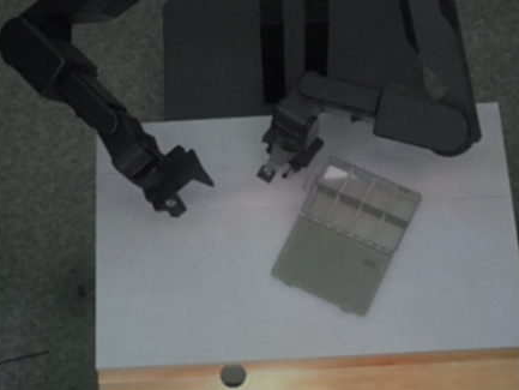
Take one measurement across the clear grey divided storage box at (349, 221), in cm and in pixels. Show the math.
Physical span ≈ 26.7 cm
Edges: (315, 296), (371, 173)
Span in pixels = √((371 - 315)² + (296 - 173)²) = 135 px
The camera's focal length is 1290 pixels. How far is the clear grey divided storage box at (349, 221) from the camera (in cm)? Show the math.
Distance = focal length × physical span / span in pixels = 1290 × 26.7 / 135 = 255.1 cm
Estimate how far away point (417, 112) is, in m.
2.250
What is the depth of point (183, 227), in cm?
247.9
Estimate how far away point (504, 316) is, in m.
2.403
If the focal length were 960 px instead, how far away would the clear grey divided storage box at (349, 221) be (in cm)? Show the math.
Distance = focal length × physical span / span in pixels = 960 × 26.7 / 135 = 189.9 cm
